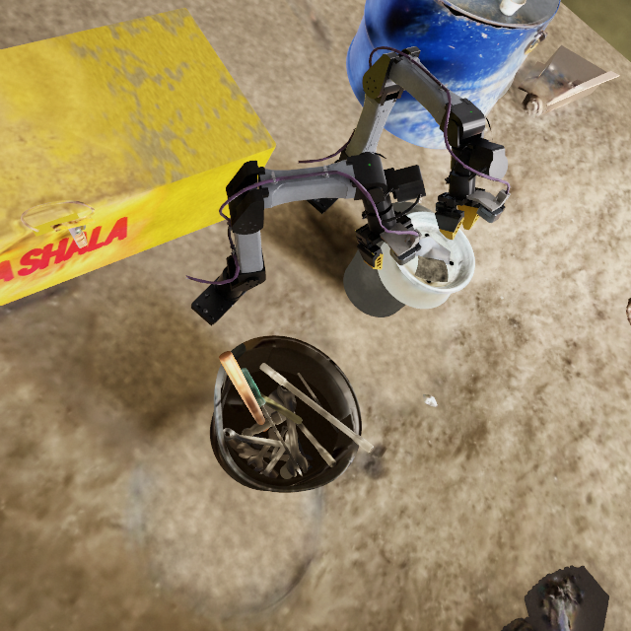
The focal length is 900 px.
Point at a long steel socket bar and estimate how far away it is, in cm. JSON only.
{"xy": [264, 367], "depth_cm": 195.3}
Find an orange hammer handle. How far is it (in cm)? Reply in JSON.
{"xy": [248, 395], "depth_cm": 187.2}
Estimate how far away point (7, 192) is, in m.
1.699
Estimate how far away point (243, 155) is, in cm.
193.9
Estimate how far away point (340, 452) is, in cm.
191.1
